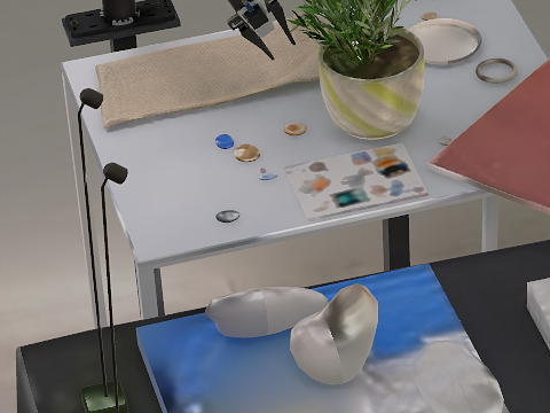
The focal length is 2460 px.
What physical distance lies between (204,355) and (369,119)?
59.6cm

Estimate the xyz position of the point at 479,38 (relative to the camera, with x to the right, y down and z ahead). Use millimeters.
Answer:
(371, -304, 4470)

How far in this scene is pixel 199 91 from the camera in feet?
14.383

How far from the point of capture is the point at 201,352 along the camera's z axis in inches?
150.70

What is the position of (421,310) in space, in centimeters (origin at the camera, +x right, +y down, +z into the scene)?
(23.0, 16.3, 388.0)

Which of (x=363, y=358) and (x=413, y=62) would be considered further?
(x=413, y=62)

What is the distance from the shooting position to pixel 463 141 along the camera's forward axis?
4.217 m

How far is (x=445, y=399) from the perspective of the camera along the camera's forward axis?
12.139ft

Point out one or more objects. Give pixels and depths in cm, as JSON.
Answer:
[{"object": "ring", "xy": [487, 78], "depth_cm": 437.0}, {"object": "colourful sheet", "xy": [376, 168], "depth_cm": 419.0}, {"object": "saucer", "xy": [454, 37], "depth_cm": 448.6}, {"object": "green plant", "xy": [378, 86], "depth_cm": 415.0}, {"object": "brown oval disc", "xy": [249, 154], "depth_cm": 423.9}, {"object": "lamp", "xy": [91, 402], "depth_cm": 376.9}]

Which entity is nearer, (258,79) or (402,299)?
(402,299)

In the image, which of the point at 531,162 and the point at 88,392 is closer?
the point at 88,392

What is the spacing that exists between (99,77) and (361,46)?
553 millimetres

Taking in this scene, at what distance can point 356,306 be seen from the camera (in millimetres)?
3747

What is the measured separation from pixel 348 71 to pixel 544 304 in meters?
0.594

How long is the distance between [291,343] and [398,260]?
1.355m

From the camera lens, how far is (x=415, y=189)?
4.135 m

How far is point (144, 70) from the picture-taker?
4.448 meters

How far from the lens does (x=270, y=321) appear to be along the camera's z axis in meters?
3.818
